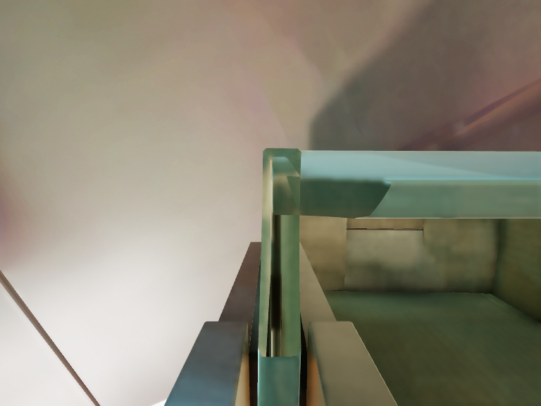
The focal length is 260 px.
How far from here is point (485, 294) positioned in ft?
0.548

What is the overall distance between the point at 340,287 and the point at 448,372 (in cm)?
7.1

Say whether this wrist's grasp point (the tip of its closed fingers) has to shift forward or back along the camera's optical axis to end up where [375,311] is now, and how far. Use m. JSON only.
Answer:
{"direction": "forward", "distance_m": 0.063}

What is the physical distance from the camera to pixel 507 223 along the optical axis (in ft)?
0.513

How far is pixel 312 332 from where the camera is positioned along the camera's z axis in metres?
0.034

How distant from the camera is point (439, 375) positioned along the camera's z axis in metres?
0.103

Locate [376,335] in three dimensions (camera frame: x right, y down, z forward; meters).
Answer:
(0.052, 0.065, 0.127)

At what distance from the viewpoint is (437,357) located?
113 millimetres

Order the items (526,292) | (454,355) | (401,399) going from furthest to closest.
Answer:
(526,292) → (454,355) → (401,399)

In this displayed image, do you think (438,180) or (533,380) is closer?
(438,180)

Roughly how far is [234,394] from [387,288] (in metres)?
0.170

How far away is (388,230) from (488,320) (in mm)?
67

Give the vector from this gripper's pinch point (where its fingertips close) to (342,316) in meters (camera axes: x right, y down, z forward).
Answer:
(0.038, 0.042, 0.058)

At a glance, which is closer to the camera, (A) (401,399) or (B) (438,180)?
(B) (438,180)

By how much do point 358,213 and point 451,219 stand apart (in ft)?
0.597

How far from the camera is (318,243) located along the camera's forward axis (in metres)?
0.165

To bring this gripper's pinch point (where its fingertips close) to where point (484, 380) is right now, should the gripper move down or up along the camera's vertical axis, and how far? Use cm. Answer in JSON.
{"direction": "down", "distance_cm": 4.8}

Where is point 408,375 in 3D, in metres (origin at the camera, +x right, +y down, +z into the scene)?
(0.055, 0.068, 0.103)

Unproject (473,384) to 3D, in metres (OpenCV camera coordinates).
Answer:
(0.078, 0.069, 0.099)

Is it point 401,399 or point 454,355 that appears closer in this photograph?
point 401,399

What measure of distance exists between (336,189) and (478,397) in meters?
0.119

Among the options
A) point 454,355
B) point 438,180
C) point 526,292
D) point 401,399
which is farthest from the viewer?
point 526,292

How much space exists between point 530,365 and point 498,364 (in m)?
0.013

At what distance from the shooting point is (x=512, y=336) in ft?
0.416

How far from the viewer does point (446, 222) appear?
0.165 metres

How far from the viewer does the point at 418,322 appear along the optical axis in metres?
0.138

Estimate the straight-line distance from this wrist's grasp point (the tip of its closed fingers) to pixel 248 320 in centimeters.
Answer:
4.0
